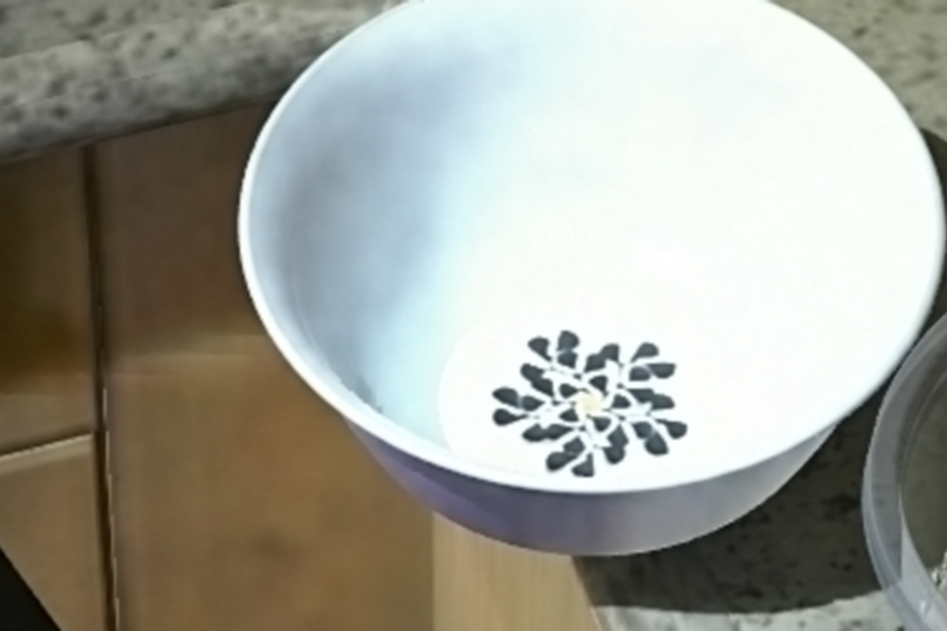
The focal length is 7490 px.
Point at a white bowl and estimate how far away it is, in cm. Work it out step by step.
Position in the image: (678, 301)
Endpoints: (245, 277), (941, 277)
Size in pixels = 941 - 245 = 696 px
True size ≈ 14.5 cm
Distance from the camera = focal length × true size / size in pixels = 7490 × 14.5 / 696 = 156.0 cm
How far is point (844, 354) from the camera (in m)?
1.599
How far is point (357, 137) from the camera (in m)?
1.606
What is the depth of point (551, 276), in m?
1.639
